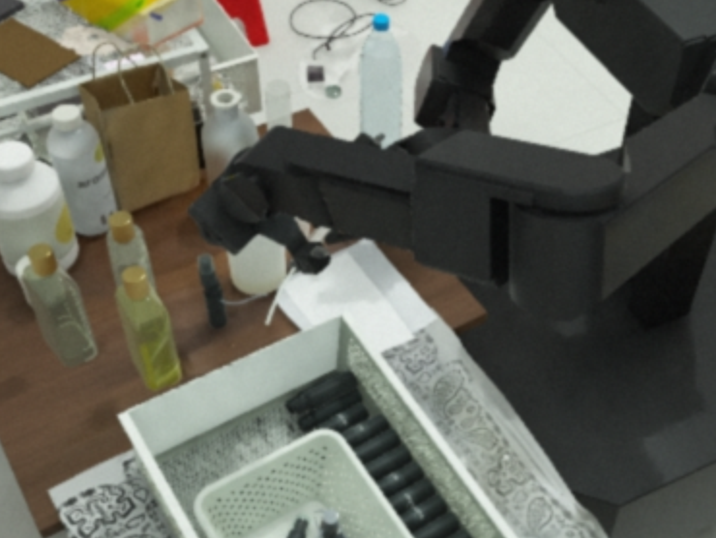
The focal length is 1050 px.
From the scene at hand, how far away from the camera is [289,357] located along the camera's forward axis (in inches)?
48.42

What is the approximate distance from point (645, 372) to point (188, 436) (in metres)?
0.67

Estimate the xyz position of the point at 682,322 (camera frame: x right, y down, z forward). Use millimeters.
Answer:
(493, 81, 1556)

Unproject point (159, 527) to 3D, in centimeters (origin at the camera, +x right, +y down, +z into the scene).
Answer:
(-21.3, 27.9, 117.0)

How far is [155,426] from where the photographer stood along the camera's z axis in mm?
1179

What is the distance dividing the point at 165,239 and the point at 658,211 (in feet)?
2.71

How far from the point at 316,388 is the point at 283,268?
0.21m

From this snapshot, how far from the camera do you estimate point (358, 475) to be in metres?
1.12

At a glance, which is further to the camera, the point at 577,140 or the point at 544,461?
the point at 577,140

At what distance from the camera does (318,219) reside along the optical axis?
37.88 inches

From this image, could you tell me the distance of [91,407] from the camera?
1287 mm

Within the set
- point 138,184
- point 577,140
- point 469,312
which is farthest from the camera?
point 577,140

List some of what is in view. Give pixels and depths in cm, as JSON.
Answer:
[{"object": "yellow tissue pack", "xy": [132, 12], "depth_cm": 145.6}, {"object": "brown paper bag", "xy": [165, 146], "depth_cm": 145.9}, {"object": "white mesh tray", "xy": [159, 426], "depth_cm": 118.4}]

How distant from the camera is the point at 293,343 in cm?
121.3

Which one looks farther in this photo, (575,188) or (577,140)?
(577,140)

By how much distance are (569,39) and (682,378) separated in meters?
1.21

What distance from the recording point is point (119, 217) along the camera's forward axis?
125.8 centimetres

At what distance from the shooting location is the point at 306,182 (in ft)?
3.06
